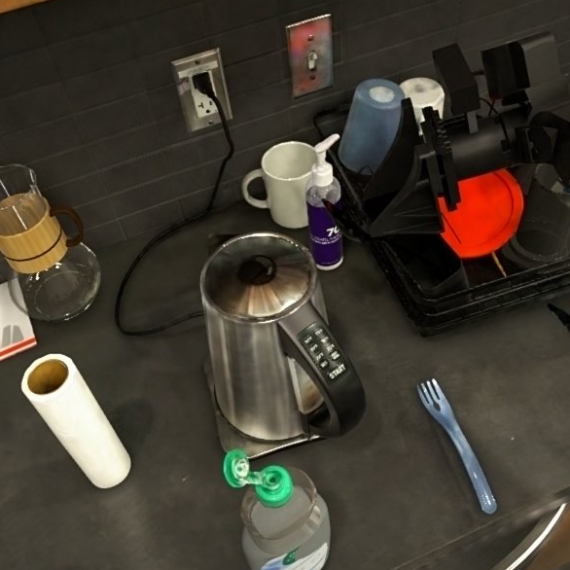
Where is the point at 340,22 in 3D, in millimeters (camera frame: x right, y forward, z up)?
(79, 869, 369)

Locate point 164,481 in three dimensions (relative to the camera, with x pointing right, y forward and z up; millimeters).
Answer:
(-142, 730, -232)

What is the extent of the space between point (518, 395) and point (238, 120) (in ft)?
1.78

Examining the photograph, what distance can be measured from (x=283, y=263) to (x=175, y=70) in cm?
36.5

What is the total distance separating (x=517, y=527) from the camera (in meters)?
0.73

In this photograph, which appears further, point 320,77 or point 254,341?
point 320,77

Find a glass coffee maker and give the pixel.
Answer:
(34, 241)

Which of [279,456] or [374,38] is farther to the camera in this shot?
[374,38]

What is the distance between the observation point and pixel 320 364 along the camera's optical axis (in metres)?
0.57

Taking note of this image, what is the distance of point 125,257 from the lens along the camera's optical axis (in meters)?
0.97

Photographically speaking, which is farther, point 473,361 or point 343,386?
point 473,361

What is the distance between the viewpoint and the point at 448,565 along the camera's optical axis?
72.9 centimetres

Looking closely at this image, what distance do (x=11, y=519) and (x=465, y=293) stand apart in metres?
0.59

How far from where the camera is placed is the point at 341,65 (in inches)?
36.22

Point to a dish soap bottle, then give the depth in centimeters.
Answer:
[277, 493], 48.5 centimeters

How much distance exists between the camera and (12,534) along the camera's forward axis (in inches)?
27.83

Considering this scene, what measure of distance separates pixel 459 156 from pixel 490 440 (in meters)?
0.33

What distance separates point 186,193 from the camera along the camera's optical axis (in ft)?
3.20

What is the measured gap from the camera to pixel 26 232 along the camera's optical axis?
2.575 ft

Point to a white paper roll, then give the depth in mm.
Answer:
(71, 398), 593 mm

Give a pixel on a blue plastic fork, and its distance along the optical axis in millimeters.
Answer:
(445, 421), 741 millimeters

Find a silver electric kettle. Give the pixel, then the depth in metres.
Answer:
[255, 313], 0.577 metres
